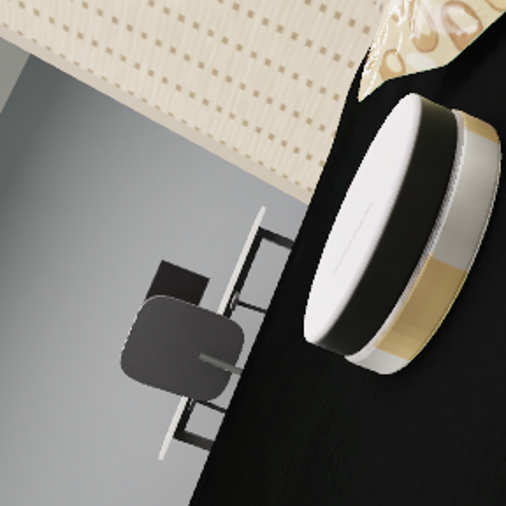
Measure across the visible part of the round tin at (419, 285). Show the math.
Real size ≈ 6.9 cm
Opposite edges: (382, 373), (489, 124)
Size in the image = √((489 − 382)² + (373 − 124)²) = 271 px
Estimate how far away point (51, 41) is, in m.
1.031
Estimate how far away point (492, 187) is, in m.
0.149
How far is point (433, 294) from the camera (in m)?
0.146
